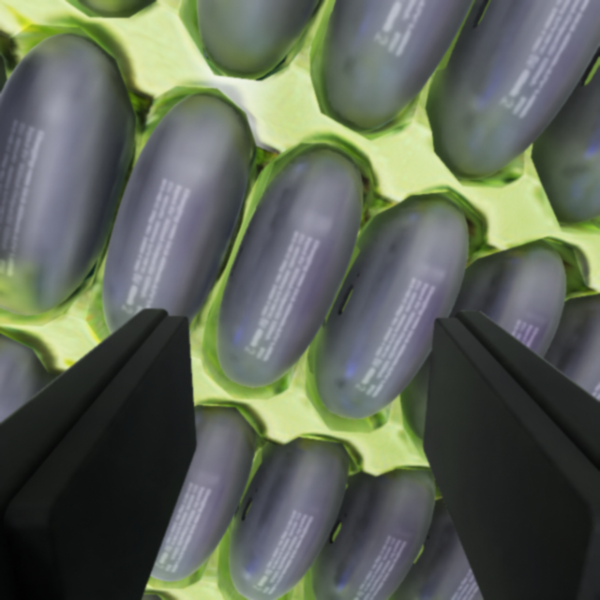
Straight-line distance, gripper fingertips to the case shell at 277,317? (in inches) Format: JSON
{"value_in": 1.7}
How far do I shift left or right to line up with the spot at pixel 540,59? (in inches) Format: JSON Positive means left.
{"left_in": -1.9}
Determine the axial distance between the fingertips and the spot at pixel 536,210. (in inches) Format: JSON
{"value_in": 2.2}
